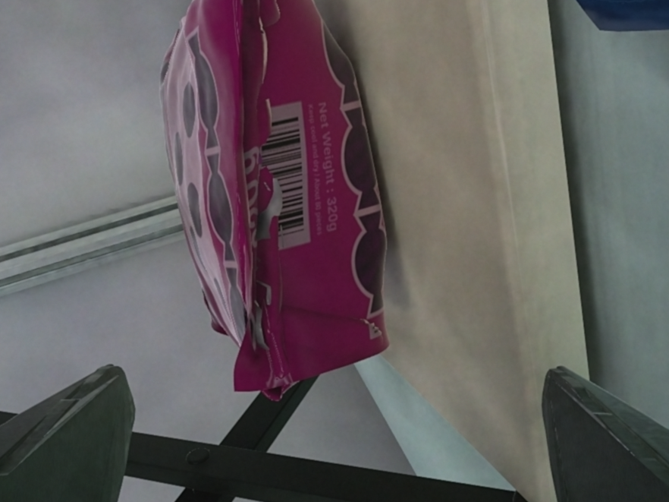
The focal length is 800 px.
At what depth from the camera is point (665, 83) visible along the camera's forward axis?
178mm

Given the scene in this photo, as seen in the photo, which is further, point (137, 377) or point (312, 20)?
point (137, 377)

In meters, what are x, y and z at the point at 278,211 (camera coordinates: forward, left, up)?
(0.243, 0.017, 0.012)

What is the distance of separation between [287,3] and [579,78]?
85 mm

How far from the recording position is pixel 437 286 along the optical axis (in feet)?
0.874

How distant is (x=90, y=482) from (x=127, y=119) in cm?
56.6

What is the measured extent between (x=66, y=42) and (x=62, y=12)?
0.024 metres

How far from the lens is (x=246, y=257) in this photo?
0.237 m

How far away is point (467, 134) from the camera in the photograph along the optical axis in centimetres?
21.1

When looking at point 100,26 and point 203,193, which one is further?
point 100,26

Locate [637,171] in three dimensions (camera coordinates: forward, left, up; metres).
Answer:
(0.196, -0.075, 0.020)

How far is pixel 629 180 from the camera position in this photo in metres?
0.201

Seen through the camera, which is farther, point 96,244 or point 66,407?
point 96,244

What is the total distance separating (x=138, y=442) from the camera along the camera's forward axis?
0.342 m

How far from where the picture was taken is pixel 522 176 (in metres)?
0.203

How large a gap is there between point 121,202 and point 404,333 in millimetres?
465

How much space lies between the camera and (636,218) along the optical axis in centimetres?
20.3
